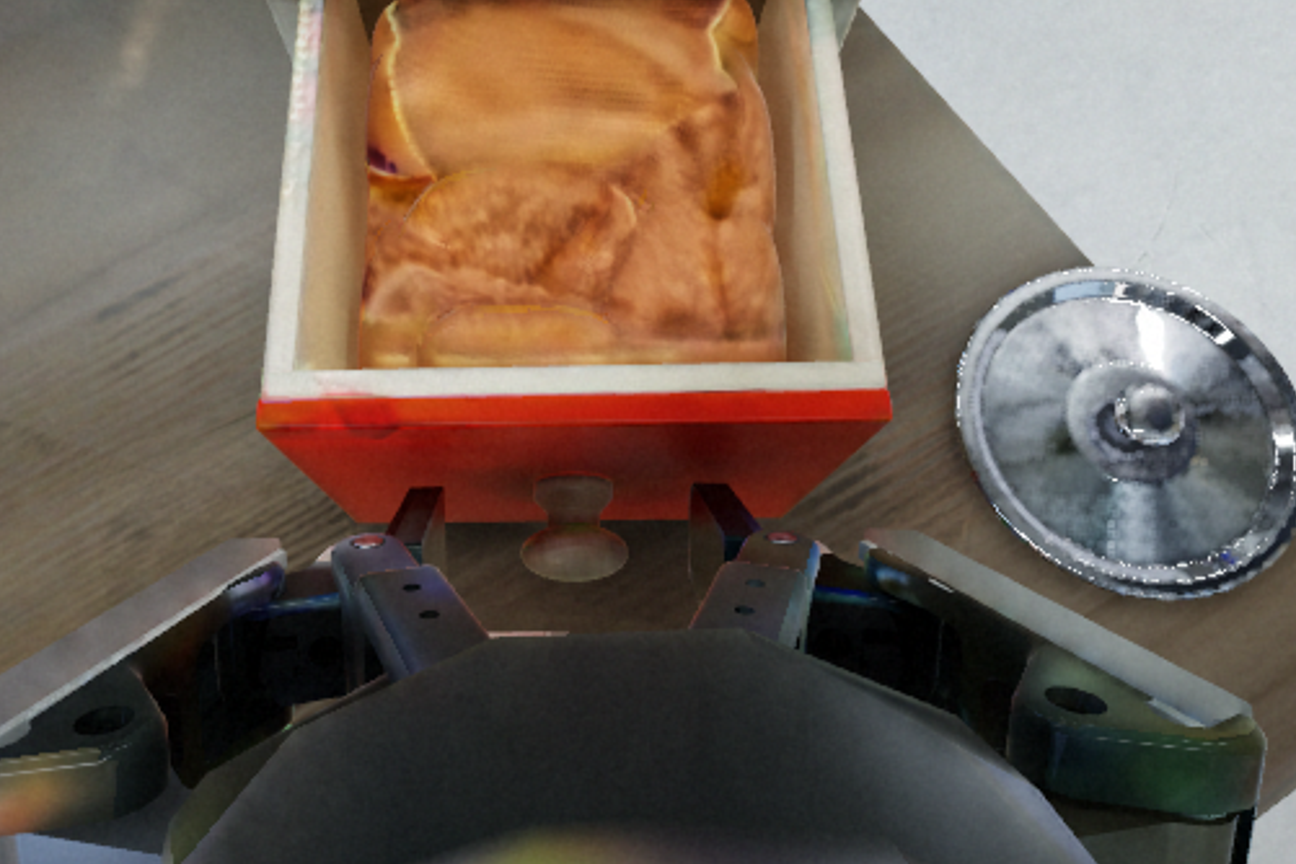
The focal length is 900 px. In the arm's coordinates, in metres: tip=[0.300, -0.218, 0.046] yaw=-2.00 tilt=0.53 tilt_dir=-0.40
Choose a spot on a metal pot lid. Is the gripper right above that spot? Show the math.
Metal pot lid: pixel (1186, 397)
Where the gripper would land: (566, 527)
Offset right in the picture ≈ 0.177 m
Offset up in the picture ≈ 0.046 m
Picture right, in the arm's axes = (cos(yaw), sin(yaw)) = (cos(-2.00), sin(-2.00)) = (-0.416, -0.909)
Picture up, in the arm's axes = (-sin(yaw), cos(yaw)) = (0.909, -0.416)
Move = offset right × picture right + offset up × picture up = 0.177 × (-0.416, -0.909) + 0.046 × (0.909, -0.416) = (-0.032, -0.180) m
New position = tip + move = (0.300, -0.218) + (-0.032, -0.180) = (0.268, -0.398) m
Length of the move = √((-0.032)² + (-0.180)²) = 0.183 m
Lined up (within 0.02 m)? 0.183 ≥ 0.02, so no
